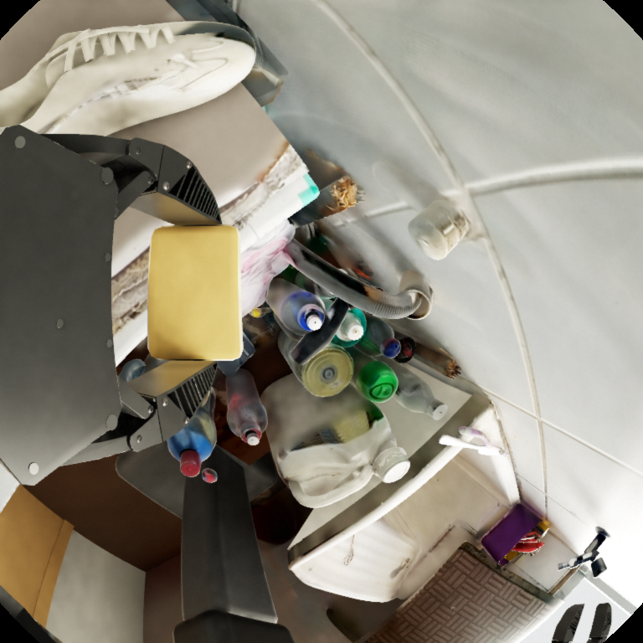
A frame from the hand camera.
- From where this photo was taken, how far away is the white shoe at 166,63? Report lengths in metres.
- About 0.136 m
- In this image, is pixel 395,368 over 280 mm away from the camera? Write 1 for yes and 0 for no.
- 1
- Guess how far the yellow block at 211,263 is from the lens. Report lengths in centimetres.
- About 15.0 cm
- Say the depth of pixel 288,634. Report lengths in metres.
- About 0.355 m
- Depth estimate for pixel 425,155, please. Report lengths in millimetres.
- About 200 mm
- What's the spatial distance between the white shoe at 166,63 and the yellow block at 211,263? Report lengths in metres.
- About 0.169 m
